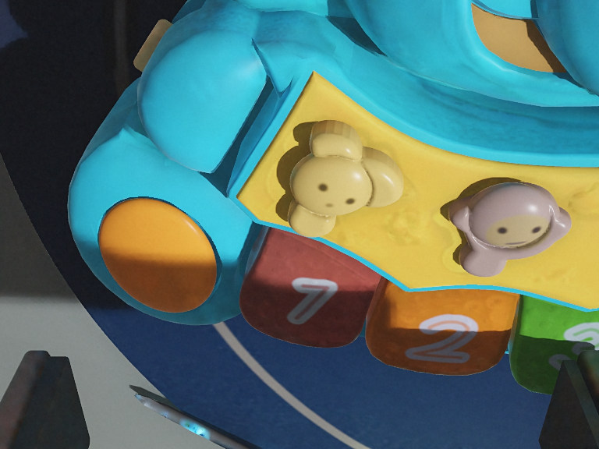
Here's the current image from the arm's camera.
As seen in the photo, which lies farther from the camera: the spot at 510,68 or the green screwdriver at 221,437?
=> the green screwdriver at 221,437
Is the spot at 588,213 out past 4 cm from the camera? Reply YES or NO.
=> YES
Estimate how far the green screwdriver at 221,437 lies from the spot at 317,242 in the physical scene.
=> 10.4 cm
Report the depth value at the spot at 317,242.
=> 11.1 cm
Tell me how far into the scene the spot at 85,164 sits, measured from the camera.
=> 11.2 cm
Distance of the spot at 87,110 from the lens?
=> 14.6 cm
